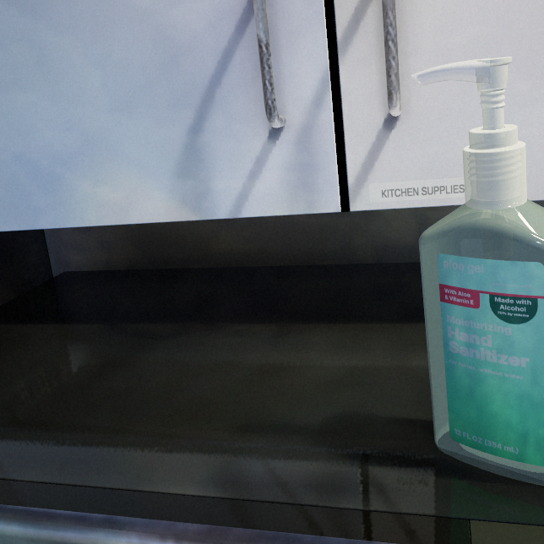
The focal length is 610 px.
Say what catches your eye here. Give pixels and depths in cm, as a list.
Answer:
- green soap bottle (495, 318): 28.8 cm

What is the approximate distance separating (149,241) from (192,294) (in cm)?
24.2

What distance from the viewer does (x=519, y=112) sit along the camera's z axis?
1.345 feet

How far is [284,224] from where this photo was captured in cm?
82.0

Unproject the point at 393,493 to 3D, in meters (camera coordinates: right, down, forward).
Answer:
(0.062, 0.113, 0.313)

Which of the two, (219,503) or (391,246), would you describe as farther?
(391,246)

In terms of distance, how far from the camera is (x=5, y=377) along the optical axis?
19.70 inches

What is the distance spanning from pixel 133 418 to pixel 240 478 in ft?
0.357

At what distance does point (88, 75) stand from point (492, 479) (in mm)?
402

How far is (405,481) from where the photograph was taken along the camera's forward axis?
321 mm

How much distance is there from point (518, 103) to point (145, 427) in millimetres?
330

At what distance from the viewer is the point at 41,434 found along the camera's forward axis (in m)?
0.405

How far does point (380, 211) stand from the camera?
0.783 meters

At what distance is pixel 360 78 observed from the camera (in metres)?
0.428

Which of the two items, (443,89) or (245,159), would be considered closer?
(443,89)

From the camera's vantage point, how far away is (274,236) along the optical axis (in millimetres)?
828

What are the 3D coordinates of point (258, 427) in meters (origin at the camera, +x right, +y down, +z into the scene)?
(-0.009, 0.098, 0.387)
